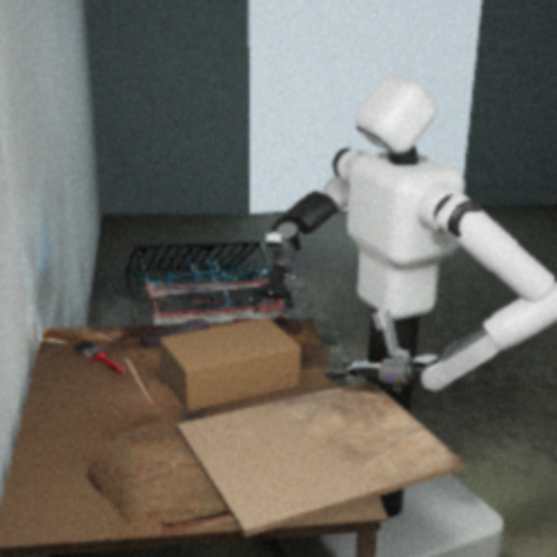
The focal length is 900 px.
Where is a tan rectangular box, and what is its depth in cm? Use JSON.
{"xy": [257, 359], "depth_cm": 223.3}
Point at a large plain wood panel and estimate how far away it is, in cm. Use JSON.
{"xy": [388, 453], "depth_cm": 202.2}
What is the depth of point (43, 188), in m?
2.998
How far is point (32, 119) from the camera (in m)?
2.794
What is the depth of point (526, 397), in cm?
373.6
